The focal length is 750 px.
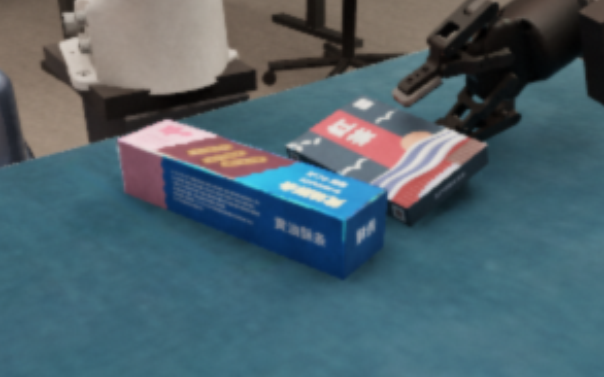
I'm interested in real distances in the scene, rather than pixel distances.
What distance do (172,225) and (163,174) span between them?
0.040 m

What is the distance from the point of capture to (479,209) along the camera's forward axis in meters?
0.595

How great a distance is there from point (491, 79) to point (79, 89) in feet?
1.434

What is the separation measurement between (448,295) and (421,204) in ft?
0.316

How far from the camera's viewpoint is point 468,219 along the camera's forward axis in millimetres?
580

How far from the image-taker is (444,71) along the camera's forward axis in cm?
60.5

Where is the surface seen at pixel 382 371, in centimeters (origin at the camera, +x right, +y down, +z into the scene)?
(4.6, 10.6, 42.4)

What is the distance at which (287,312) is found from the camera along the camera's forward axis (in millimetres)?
475

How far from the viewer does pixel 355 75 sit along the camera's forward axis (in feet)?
2.895

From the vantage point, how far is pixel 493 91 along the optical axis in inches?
25.34

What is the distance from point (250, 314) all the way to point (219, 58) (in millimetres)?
413

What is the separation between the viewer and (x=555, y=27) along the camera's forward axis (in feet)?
2.013

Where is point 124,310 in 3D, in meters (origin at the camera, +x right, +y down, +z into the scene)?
(-0.112, 0.077, 0.479)

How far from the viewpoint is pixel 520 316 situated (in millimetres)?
470

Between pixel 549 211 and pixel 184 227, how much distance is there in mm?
288

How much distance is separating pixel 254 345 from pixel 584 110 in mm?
507

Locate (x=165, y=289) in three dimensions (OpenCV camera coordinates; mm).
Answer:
(-89, 67, 498)

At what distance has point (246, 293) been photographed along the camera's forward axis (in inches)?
19.44
